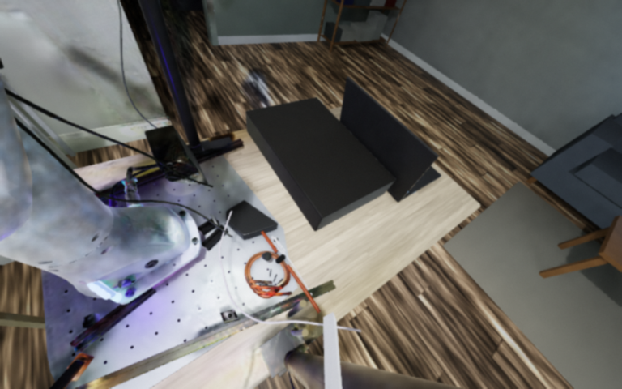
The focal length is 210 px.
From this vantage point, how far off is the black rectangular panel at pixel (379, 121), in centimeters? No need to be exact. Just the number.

63

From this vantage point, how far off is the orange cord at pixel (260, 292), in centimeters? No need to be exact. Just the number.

47

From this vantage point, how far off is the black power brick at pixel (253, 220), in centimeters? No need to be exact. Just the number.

55

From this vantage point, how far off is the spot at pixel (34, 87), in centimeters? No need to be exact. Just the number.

110

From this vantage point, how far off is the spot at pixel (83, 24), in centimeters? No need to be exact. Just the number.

103

